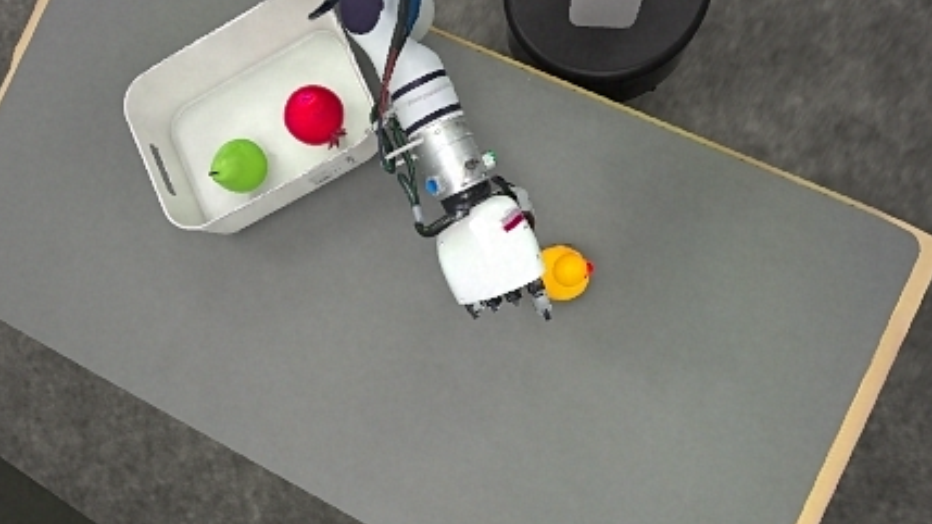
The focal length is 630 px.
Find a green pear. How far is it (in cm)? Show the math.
Pixel: (246, 170)
Opposite edges: (220, 148), (259, 186)
Size in pixels = √((259 − 220)² + (186 − 148)²) = 54 px
Actual size ≈ 6.5 cm
Distance from the camera = focal length × actual size / size in pixels = 630 × 6.5 / 54 = 75.8 cm
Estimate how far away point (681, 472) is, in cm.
74.5
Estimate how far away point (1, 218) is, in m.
0.902
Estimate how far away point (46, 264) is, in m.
0.887
